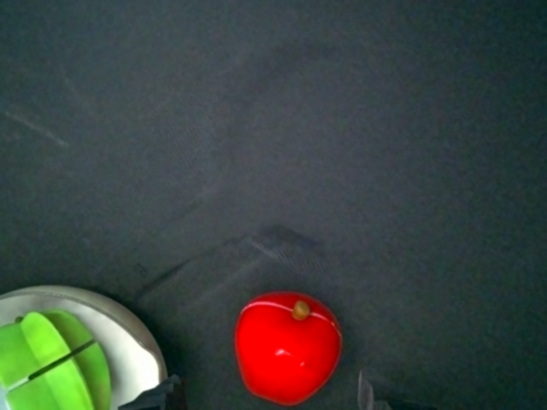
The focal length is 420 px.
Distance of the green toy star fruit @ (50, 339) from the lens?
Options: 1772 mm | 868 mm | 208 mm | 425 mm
208 mm

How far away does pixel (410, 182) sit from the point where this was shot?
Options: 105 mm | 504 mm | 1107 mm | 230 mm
230 mm

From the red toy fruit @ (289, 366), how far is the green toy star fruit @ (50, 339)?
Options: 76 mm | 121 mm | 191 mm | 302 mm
121 mm

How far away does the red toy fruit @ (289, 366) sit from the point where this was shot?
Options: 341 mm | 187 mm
187 mm

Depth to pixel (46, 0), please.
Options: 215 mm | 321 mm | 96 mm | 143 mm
215 mm

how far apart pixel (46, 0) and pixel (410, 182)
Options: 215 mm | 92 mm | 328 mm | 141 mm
215 mm

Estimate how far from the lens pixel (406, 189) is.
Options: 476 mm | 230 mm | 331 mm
230 mm

